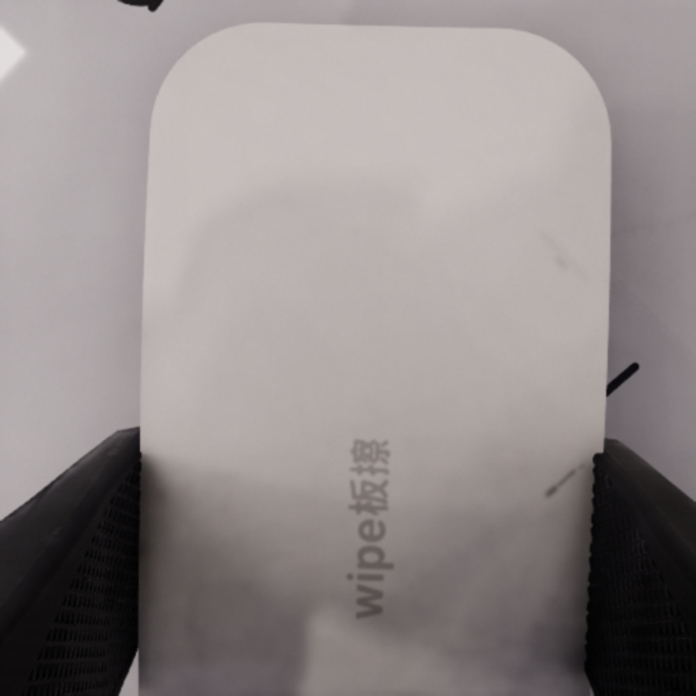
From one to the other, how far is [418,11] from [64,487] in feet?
0.377

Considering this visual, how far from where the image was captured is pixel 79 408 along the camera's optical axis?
0.550 feet

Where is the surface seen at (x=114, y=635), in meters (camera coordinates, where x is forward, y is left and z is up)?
(0.102, 0.029, -0.035)

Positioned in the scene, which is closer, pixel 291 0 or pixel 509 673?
pixel 509 673

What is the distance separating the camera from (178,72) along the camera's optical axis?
107 mm

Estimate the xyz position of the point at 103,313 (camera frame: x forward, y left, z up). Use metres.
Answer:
(0.166, 0.049, 0.007)

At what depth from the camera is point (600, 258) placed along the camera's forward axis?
0.344 feet

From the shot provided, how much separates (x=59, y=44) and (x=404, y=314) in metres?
0.103

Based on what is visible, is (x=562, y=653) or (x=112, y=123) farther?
(x=112, y=123)

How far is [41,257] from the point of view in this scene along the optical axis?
0.165 meters

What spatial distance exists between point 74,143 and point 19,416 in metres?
0.056

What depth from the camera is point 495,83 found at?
10.6 cm

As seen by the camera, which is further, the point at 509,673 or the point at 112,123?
the point at 112,123

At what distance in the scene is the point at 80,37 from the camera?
162mm

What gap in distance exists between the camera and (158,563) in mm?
107

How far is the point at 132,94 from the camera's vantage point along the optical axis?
163 millimetres
